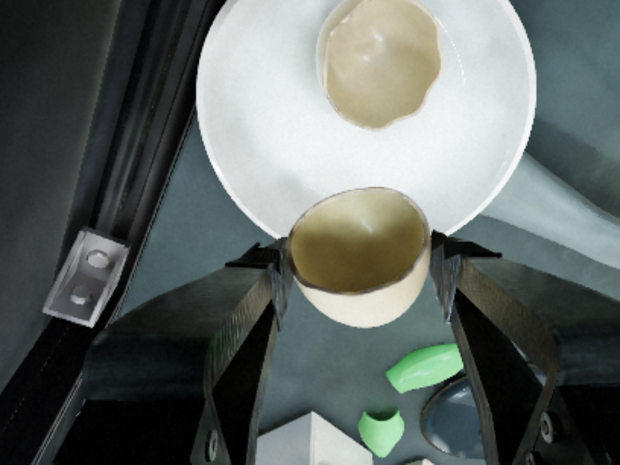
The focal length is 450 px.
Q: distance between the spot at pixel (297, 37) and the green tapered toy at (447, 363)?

Approx. 19.9 cm.

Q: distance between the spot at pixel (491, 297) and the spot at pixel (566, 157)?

Approx. 13.5 cm.

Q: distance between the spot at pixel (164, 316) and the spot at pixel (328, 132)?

Approx. 12.7 cm.

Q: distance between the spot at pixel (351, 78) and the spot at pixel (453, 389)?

Approx. 21.1 cm.

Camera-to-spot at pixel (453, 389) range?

Approx. 28.3 cm.

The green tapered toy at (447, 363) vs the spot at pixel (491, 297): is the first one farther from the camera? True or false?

True.

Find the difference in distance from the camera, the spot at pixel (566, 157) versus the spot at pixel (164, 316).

Approx. 11.1 cm.

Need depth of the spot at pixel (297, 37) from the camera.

Approx. 17.3 cm.

